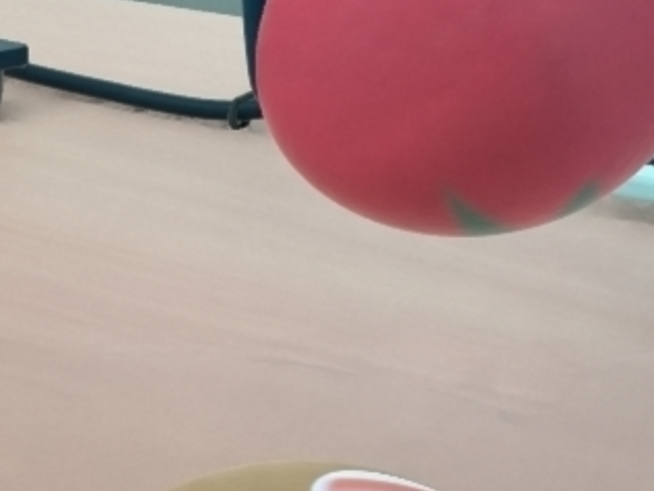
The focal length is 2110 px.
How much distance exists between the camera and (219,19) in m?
0.765

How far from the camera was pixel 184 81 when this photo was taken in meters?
0.650

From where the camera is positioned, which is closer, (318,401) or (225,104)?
(318,401)

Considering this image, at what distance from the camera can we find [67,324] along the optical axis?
1.346 ft

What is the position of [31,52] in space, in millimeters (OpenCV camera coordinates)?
(-97, -64, 692)

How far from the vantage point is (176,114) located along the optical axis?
0.597 meters

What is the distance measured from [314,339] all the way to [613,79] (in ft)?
0.621

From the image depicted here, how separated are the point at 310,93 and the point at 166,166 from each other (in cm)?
31.2

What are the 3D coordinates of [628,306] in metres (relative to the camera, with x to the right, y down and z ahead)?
(0.062, 0.012, 0.432)

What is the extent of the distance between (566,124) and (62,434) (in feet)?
0.502

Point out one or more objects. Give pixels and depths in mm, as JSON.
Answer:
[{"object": "red tomato", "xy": [522, 67], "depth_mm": 219}]

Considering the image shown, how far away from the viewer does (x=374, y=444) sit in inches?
13.86

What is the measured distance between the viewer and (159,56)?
0.690m

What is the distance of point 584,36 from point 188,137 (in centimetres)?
36.2

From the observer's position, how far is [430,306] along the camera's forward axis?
429mm

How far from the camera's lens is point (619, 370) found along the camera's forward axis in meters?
0.393

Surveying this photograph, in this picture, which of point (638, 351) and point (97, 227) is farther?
point (97, 227)
